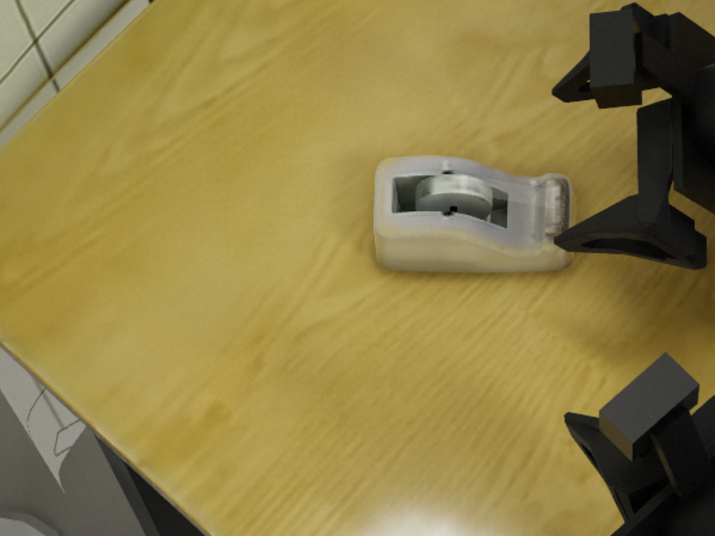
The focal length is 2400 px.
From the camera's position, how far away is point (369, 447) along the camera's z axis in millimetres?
1372

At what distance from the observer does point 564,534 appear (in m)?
1.34

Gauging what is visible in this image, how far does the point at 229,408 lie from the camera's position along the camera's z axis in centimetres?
138.7

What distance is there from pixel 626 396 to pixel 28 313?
18.10 inches

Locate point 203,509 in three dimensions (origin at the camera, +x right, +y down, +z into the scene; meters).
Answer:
(-0.088, 0.137, 1.364)

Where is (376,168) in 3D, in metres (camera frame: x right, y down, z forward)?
(0.011, -0.060, 1.442)

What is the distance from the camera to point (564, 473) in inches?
53.46

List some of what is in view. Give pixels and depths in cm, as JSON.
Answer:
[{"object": "grey tape dispenser", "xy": [410, 207], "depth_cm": 142.2}]

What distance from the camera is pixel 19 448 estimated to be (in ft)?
7.14

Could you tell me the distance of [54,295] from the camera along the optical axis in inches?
56.05

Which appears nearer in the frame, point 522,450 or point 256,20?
point 522,450

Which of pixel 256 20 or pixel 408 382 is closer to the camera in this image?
pixel 408 382

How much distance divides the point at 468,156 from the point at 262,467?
229 mm

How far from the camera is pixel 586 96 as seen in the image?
1.34 metres

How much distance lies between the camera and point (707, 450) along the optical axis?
114.3 cm

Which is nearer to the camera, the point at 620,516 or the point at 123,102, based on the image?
the point at 620,516

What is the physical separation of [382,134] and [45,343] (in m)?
0.24

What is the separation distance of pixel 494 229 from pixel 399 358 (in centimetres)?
9.3
